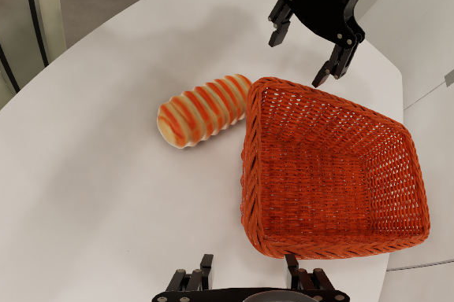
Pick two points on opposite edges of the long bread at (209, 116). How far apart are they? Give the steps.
Physical span: about 6.2 cm
Endpoints: (197, 86), (217, 133)
Span in the image = sqrt((217 - 197)^2 + (133 - 86)^2) = 51 px
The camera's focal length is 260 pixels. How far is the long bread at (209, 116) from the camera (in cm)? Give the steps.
Depth = focal length * physical span / span in the image = 260 * 6.2 / 51 = 31.6 cm
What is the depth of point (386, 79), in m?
0.612
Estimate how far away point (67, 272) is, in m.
0.192
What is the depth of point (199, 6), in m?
0.448
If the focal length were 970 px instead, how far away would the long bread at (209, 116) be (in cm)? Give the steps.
Depth = focal length * physical span / span in the image = 970 * 6.2 / 51 = 117.9 cm
